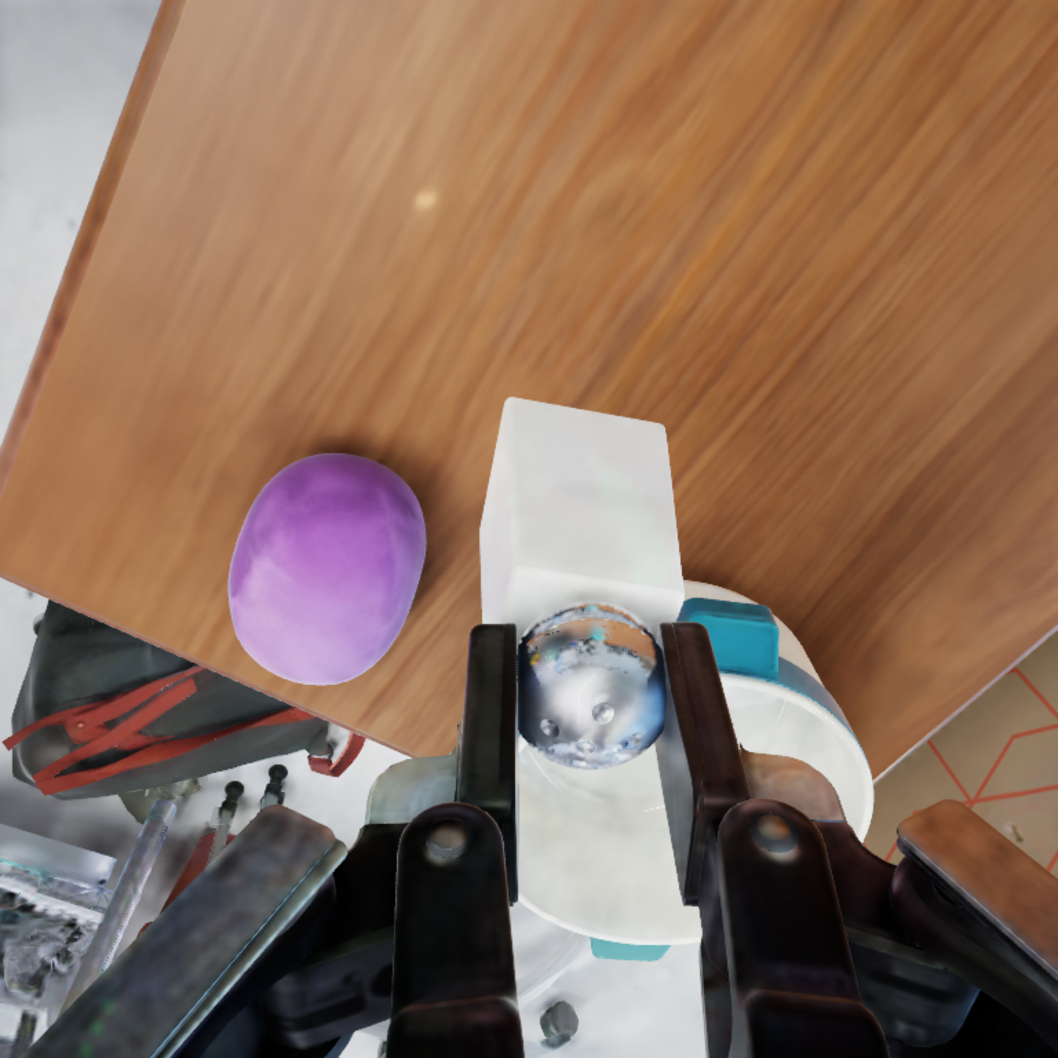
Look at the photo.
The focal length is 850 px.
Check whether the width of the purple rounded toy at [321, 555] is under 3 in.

yep

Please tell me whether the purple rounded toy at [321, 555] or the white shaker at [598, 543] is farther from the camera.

the purple rounded toy

